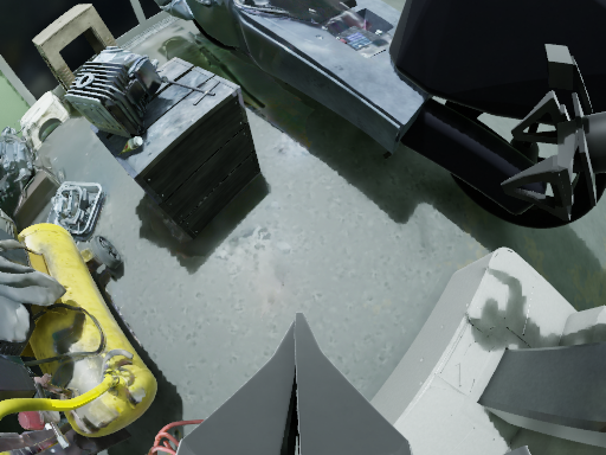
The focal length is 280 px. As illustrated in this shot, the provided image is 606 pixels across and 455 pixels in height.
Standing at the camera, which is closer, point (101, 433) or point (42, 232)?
point (101, 433)

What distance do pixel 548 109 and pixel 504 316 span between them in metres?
0.40

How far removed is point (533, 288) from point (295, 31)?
80.0cm

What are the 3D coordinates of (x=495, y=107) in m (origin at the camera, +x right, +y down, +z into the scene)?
(0.374, -0.233, 0.417)

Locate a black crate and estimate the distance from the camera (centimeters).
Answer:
(192, 155), 54.8 centimeters

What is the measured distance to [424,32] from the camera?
0.41 meters

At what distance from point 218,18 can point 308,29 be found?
30.0cm

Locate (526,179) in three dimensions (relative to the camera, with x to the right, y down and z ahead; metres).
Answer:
(0.209, -0.045, 0.200)

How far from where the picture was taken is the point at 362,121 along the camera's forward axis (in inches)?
23.53

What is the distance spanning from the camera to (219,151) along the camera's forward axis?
0.61 meters

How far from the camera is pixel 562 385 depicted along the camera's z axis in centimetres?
21.4

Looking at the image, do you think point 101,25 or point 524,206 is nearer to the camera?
point 524,206

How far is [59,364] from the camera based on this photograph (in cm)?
34.6

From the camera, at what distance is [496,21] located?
11.49 inches

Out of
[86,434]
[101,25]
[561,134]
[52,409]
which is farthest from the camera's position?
[101,25]

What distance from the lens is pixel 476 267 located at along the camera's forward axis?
1.724 ft

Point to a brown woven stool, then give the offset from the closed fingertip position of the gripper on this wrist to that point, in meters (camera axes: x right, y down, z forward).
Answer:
(64, 33), offset (-0.979, -0.837, 0.530)

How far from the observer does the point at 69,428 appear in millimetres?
313

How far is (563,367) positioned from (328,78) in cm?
68.1

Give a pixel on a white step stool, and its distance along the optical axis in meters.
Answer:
(40, 108), 0.882 meters
